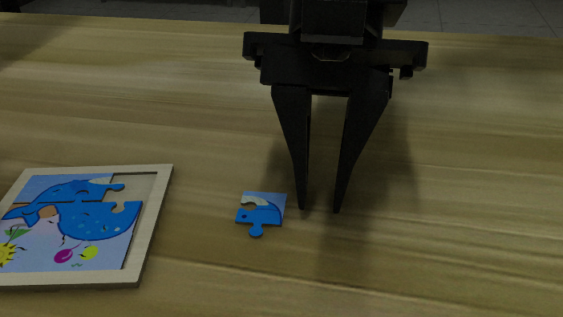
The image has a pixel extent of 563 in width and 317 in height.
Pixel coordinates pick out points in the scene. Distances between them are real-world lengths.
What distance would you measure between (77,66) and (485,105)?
0.420m

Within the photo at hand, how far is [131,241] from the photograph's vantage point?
0.875 feet

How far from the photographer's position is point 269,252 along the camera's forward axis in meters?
0.262

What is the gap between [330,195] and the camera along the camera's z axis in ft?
0.993

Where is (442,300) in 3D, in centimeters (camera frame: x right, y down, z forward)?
(8.2, 7.3, 23.2)

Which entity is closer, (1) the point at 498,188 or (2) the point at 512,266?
(2) the point at 512,266

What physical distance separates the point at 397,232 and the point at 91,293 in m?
0.178

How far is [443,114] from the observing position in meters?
0.387

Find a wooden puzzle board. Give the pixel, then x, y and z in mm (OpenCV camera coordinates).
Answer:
(139, 184), at (-99, 19, 312)

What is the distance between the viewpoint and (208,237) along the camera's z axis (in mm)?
272

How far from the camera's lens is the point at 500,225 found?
276mm

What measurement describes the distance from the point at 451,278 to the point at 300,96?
128 millimetres

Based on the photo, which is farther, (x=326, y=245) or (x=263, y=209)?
(x=263, y=209)

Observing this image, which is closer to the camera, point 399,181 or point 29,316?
point 29,316

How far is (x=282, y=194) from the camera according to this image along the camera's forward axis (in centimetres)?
30.0

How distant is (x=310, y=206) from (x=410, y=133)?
12.1cm

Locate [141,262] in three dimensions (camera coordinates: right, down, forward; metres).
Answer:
(-0.078, 0.058, 0.250)

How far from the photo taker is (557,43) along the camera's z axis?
508 mm
